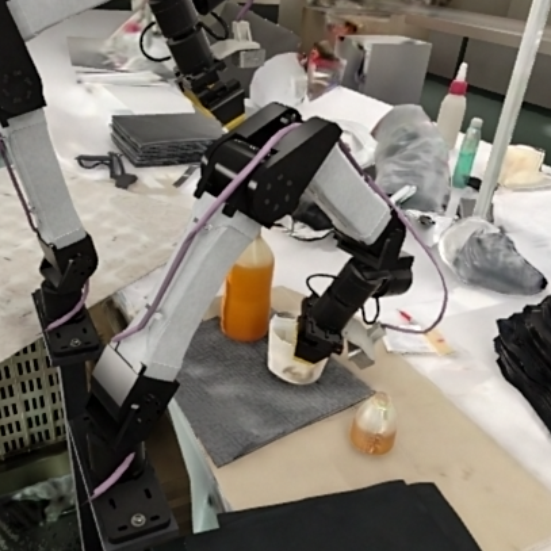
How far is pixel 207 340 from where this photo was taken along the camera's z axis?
3.433 ft

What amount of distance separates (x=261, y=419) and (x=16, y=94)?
1.823 ft

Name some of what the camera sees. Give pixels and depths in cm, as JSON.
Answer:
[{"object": "beige board", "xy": [494, 485], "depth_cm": 81.3}]

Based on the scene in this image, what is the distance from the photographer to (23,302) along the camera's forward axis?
110.7 cm

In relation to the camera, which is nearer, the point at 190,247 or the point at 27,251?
the point at 190,247

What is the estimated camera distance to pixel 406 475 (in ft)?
2.66

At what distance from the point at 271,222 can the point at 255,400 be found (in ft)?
1.31

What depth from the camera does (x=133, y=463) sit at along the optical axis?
626 millimetres

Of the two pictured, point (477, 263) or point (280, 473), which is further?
point (477, 263)

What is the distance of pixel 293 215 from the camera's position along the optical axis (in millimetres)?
1525

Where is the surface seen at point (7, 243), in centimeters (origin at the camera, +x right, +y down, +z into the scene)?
(-62.4, -7.5, 131.9)

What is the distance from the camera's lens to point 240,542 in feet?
2.22

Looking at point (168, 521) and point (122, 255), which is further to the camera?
point (122, 255)

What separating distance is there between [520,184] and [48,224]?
1.67m

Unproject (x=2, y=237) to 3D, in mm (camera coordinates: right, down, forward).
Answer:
(-647, -89, 1341)

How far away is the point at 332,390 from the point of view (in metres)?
0.95

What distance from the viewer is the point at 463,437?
0.89 meters

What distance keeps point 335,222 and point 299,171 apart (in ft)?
0.57
